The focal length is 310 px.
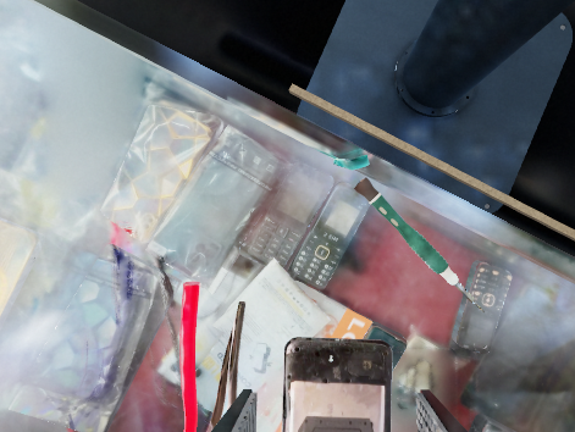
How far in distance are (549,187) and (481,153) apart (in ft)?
1.432

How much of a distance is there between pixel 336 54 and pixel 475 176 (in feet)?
1.416

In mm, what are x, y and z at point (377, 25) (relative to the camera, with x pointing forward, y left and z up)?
(685, -222, 452)

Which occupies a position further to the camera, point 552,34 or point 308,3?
point 308,3

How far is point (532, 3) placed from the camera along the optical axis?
312mm

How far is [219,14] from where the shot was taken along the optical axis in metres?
1.004

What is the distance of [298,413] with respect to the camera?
209 millimetres

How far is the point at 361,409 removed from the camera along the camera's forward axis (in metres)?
0.203

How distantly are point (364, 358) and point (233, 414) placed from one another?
0.095m

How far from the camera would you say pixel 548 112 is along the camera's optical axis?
0.862 meters

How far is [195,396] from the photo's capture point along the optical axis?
222 millimetres

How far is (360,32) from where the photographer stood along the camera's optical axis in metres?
0.691

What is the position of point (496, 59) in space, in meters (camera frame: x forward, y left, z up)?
(0.435, -0.333, 0.248)

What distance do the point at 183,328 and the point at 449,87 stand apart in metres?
0.600

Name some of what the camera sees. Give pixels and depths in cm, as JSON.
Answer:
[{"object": "curved metal tweezers", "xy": [233, 347], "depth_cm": 21.7}, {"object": "red brush", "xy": [191, 320], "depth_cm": 21.7}, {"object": "opened smartphone", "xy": [330, 421], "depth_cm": 20.6}]

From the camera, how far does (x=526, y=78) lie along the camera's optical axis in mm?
638

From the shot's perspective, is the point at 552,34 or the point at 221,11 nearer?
the point at 552,34

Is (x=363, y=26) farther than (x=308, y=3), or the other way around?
(x=308, y=3)
